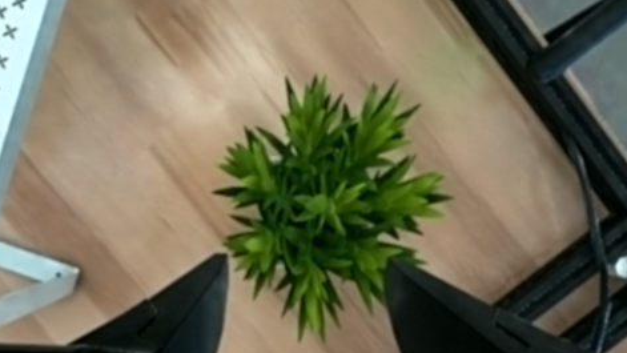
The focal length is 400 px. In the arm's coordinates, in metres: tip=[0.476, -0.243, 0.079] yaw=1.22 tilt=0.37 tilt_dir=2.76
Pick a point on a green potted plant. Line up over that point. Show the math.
Green potted plant: pixel (296, 232)
Going straight down, the gripper lands at: (284, 236)
Offset right in the image: about 0.006 m
Offset up in the image: about 0.003 m
Image right, in the arm's axes = (cos(yaw), sin(yaw)) = (cos(1.22), sin(1.22)) = (0.344, 0.939)
Image up, in the arm's axes = (-sin(yaw), cos(yaw)) = (-0.939, 0.344)
Move = offset right * image right + offset up * image up = 0.006 * (0.344, 0.939) + 0.003 * (-0.939, 0.344) = (-0.001, 0.007) m
New position = tip + move = (0.476, -0.243) + (-0.001, 0.007) = (0.475, -0.236) m
Length of the move = sqrt((-0.001)^2 + 0.007^2) = 0.007 m
Lined up before the move (within 0.02 m)? 0.007 < 0.02, so yes
